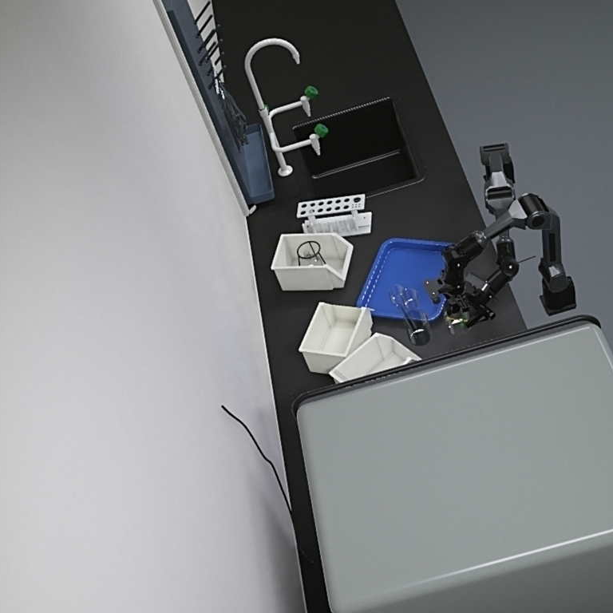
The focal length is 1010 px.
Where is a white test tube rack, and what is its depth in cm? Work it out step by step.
Pixel: (353, 221)
Opposite edges: (304, 221), (371, 213)
Size in the image = √((371 − 304)² + (221 − 213)²) = 67 px
Physical size ≈ 24.1 cm
Depth = focal length × physical size / size in the image = 1010 × 24.1 / 67 = 363.3 cm
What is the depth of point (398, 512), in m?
2.127
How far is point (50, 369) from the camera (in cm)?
133.4
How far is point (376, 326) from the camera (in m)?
3.227
